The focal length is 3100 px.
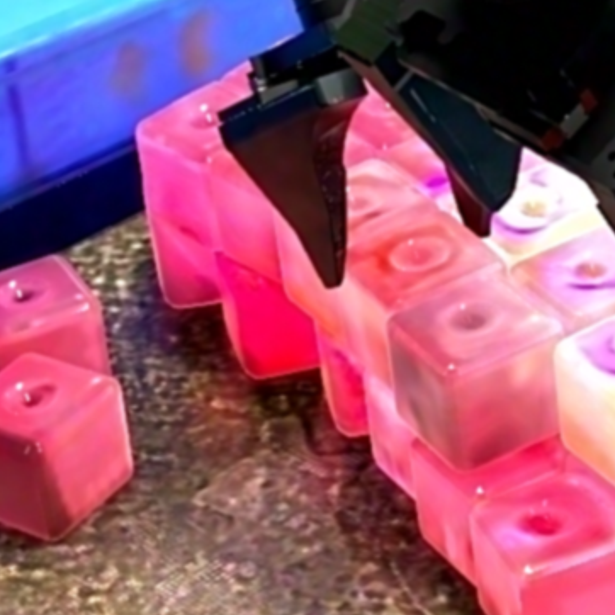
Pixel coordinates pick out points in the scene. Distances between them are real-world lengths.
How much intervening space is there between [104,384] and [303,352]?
0.377ft

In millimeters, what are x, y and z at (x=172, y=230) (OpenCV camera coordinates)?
(-64, -36, 1462)

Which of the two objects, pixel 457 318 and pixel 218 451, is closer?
pixel 457 318

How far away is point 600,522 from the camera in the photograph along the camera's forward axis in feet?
4.030

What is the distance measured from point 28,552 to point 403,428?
173mm

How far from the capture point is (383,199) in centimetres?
134.8

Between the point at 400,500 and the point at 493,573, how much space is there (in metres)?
0.116

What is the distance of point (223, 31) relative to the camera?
1.560 metres

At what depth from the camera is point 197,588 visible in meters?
1.310

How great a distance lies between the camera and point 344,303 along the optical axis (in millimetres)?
1324

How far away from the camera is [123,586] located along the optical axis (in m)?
1.317

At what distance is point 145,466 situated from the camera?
1.388 meters

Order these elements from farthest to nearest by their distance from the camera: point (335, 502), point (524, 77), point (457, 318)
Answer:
point (335, 502)
point (457, 318)
point (524, 77)

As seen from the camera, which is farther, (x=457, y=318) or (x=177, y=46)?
(x=177, y=46)

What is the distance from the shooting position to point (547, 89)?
2.857ft

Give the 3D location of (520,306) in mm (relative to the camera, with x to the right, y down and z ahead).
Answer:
(87, 0, 1265)

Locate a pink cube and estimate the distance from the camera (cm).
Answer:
(33, 469), 132.3 cm

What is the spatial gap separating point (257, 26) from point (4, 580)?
0.370 m
